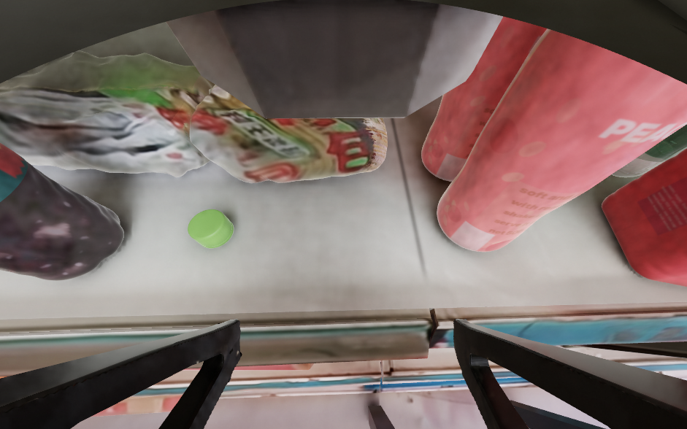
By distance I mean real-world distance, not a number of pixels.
point x=325, y=213 to point x=162, y=278 dist: 14.1 centimetres
camera-nearest of point x=65, y=197 and point x=187, y=163: point x=65, y=197
viewer distance to point x=93, y=130: 19.5 centimetres
point x=512, y=34 depth (from camera): 11.8 centimetres
straight-line distance point x=65, y=197 to point x=93, y=130: 7.4 centimetres
depth of point x=371, y=120: 18.8 centimetres
measured depth of point x=325, y=213: 21.2 centimetres
